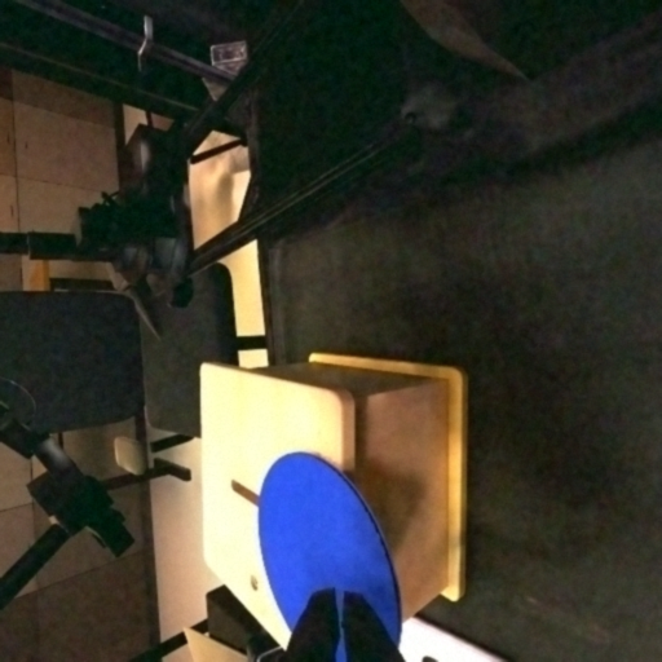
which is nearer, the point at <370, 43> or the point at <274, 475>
The point at <274, 475>.
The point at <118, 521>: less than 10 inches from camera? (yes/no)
No.
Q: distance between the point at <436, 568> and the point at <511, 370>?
5.1 inches.
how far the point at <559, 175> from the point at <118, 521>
20.2 inches.
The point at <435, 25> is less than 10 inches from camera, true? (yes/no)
Yes.
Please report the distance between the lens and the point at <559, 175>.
8.1 inches.
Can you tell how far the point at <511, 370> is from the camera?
8.9 inches.
